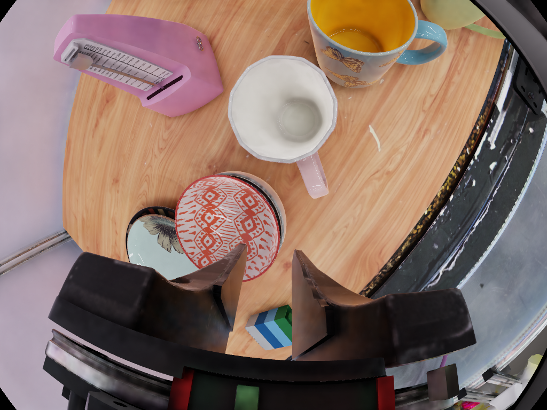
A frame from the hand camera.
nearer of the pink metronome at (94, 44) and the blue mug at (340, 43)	The pink metronome
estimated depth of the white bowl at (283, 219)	0.232 metres
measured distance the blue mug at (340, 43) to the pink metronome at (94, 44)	0.253 metres
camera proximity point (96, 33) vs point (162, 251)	Point (96, 33)
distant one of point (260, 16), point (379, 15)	Point (260, 16)
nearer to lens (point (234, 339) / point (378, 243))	Point (378, 243)
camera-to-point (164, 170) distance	0.323 metres
